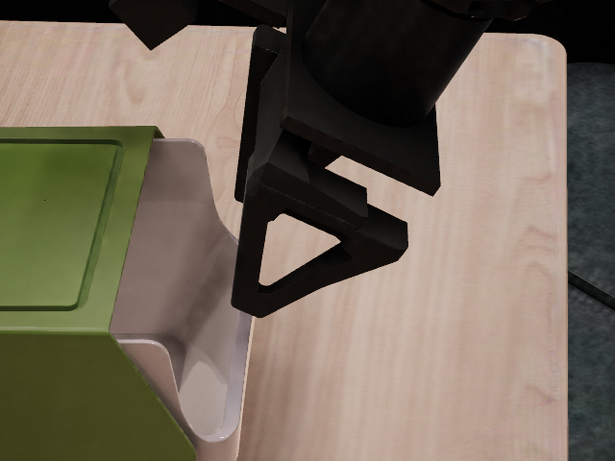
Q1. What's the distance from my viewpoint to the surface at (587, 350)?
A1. 69.7 in.

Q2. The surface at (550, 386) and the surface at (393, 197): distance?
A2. approx 6.6 in

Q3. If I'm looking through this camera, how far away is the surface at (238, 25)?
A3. About 88.0 in.

